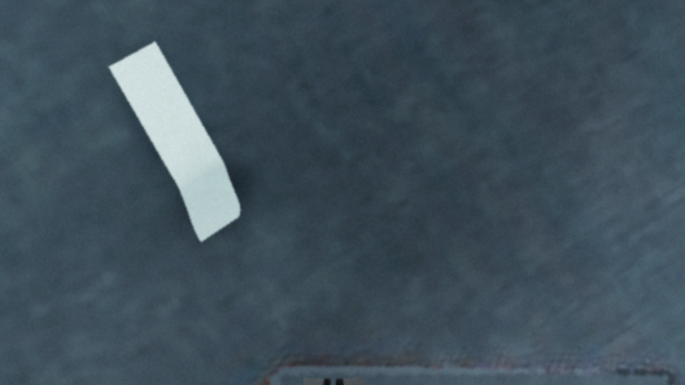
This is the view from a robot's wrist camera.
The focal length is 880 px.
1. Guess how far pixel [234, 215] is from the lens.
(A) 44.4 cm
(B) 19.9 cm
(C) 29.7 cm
C
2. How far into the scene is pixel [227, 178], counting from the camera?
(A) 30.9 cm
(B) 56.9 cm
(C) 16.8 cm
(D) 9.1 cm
A
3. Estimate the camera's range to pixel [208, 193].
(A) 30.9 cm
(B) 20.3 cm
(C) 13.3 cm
A
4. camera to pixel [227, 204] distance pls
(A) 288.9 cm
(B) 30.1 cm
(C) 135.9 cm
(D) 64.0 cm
B
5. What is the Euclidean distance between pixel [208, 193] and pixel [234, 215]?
1.7 cm.
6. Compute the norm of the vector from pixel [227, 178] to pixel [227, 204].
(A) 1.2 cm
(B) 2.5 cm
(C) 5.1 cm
A
